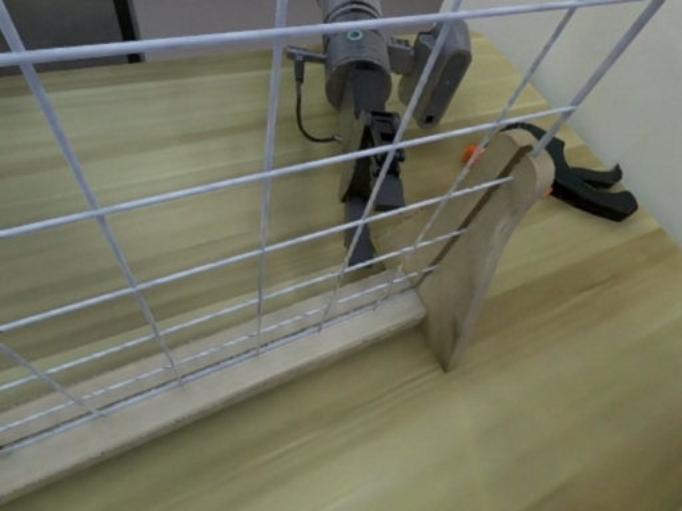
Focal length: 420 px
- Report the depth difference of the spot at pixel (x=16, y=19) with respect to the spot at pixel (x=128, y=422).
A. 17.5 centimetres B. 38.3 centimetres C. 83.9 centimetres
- A
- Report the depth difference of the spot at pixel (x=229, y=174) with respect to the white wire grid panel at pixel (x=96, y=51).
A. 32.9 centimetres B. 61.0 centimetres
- A
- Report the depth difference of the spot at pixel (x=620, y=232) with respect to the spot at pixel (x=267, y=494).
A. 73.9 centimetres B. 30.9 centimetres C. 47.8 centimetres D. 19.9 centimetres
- D
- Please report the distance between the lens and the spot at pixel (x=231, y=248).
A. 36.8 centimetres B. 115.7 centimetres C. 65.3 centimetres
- A
